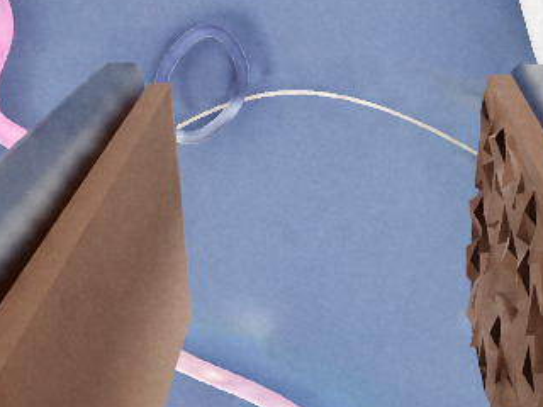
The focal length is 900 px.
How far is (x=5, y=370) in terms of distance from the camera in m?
0.04

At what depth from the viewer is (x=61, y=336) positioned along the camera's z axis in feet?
0.16

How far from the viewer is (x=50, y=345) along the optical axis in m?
0.05

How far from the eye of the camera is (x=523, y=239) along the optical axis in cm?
6.1

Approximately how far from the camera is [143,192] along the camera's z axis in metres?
0.07

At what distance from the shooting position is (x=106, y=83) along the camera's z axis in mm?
76

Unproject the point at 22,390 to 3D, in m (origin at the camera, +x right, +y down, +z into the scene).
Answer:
(-0.012, 0.009, 0.044)

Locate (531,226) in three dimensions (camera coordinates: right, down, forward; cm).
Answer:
(1.7, 0.2, 5.8)

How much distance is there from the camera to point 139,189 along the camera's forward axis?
2.71 inches

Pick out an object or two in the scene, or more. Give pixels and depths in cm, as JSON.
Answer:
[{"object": "pink wire", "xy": [223, 382], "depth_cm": 18.2}]

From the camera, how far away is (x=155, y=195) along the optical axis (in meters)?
0.07
